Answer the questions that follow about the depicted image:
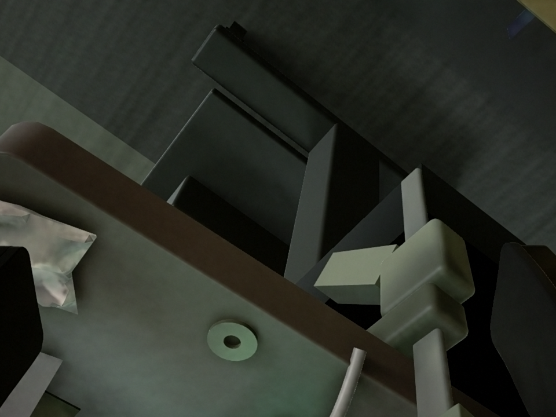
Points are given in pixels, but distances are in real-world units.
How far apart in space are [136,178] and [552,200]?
2.491ft

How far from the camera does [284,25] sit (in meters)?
1.016

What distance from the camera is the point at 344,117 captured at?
1.081 meters

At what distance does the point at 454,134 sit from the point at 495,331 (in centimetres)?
99.8

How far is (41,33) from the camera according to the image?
42.50 inches

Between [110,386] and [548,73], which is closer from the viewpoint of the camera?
[110,386]

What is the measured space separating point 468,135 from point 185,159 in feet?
1.566

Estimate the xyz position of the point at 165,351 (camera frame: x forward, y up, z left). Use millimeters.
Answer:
(259, -58, 46)

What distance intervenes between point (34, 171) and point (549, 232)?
108.6 cm

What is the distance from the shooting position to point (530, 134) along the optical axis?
1.051m

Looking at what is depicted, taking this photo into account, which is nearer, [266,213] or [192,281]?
[192,281]

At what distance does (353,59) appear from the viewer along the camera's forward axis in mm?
1028

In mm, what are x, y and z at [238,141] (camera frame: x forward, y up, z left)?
(987, 104, 61)

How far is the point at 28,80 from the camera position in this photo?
3.699 feet

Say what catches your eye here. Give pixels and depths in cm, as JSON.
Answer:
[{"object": "washer", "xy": [232, 353], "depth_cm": 25.1}]

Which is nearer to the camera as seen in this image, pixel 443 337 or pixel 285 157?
pixel 443 337

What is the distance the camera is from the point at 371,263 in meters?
0.342

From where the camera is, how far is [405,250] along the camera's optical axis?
315 mm
